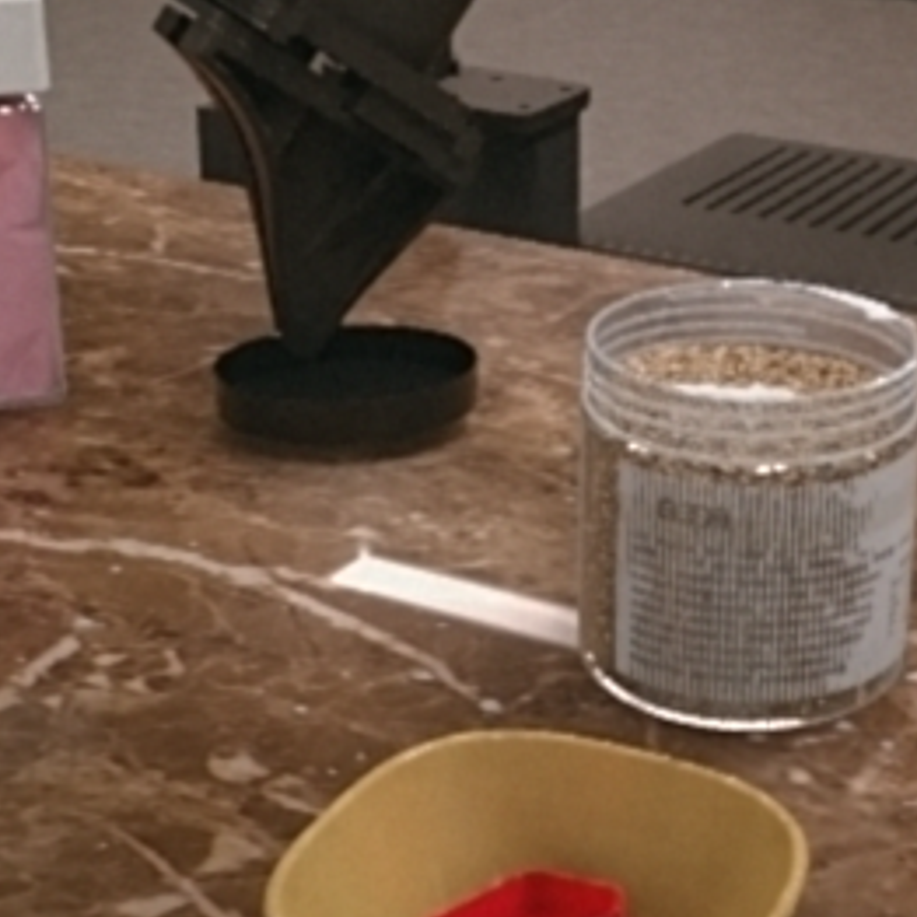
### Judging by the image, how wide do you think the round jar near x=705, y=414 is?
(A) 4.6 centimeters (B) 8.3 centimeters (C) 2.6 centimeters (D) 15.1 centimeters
B

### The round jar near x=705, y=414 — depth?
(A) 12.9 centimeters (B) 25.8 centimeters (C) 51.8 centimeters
C

